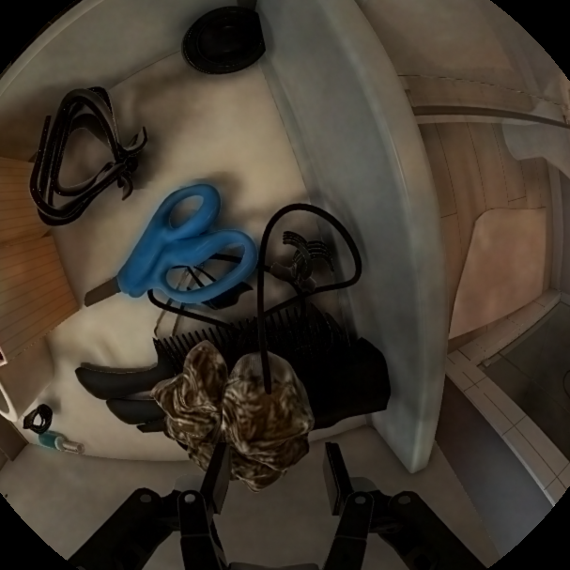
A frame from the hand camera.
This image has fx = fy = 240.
In terms of distance to the camera, between the bath mat located at (509, 242) and the patterned scrunchie located at (204, 409) the larger belongs to the bath mat.
In terms of distance to the camera, between point (100, 431) and the blue scissors located at (152, 266) the larger belongs to point (100, 431).
In terms of distance to the camera, between point (346, 430) and point (162, 175) the larger belongs to point (346, 430).
Measured in 3D, the distance from point (30, 322) to the bath mat located at (509, 242) is 146.9 centimeters.
Measured from the camera, point (292, 421) is 10.6 centimeters away.
